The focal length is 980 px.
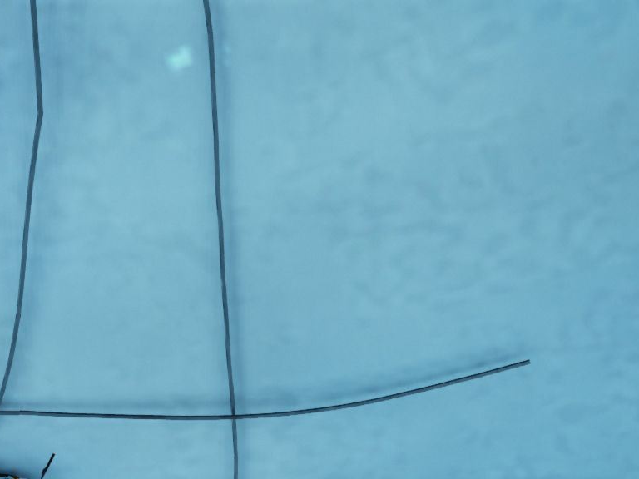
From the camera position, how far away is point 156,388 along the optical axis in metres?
0.170

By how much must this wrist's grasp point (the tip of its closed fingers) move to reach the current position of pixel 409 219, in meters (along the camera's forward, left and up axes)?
(0.056, -0.017, 0.033)

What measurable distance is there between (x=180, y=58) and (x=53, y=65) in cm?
1.8

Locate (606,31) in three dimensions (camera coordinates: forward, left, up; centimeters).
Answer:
(13.7, -4.0, 2.9)

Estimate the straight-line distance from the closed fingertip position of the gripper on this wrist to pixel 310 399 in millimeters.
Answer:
74

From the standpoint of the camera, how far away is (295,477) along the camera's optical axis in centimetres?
18.0

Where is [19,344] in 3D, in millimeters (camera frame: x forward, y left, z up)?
(167, 50, -18)

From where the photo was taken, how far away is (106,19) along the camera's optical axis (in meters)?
0.139

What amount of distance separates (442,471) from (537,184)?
59mm

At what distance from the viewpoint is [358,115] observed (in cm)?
14.4

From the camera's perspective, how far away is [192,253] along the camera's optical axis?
0.514 feet

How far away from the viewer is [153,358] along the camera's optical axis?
167 mm

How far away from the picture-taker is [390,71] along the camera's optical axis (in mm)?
141

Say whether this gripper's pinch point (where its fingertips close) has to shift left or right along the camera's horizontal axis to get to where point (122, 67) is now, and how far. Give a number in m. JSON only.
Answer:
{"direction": "left", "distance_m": 0.026}

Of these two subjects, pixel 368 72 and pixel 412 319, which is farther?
pixel 412 319

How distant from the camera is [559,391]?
168 mm

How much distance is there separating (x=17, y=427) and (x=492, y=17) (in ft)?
0.355

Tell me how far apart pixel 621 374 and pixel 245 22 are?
86 millimetres

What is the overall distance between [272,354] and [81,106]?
5.2 centimetres

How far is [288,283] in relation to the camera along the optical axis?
0.159 metres

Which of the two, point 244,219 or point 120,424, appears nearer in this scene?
point 244,219

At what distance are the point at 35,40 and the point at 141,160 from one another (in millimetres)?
24

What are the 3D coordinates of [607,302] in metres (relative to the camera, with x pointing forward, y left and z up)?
(0.159, -0.047, -0.010)
